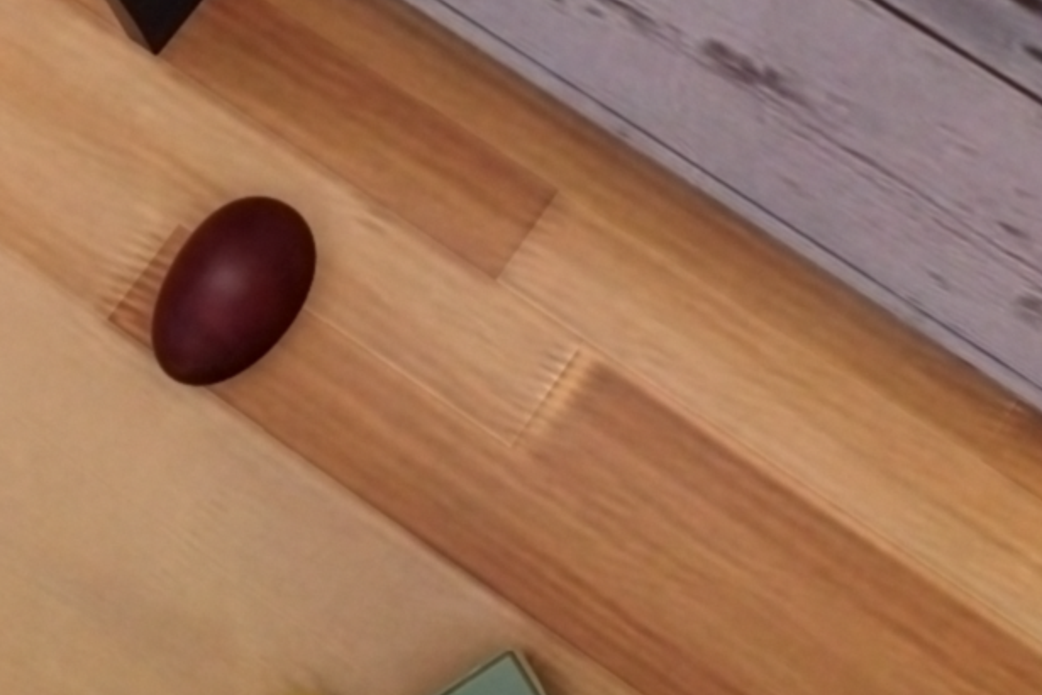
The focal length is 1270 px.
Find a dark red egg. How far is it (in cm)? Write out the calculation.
Pixel: (202, 297)
Edges: (173, 379), (289, 205)
Apparent size = √((289 − 173)² + (379 − 205)²) = 209 px
True size ≈ 5.0 cm
Depth = focal length × true size ÷ apparent size = 1270 × 5.0 ÷ 209 = 30.4 cm
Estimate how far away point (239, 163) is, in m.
0.314
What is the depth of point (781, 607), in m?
0.293
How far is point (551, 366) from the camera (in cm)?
30.4
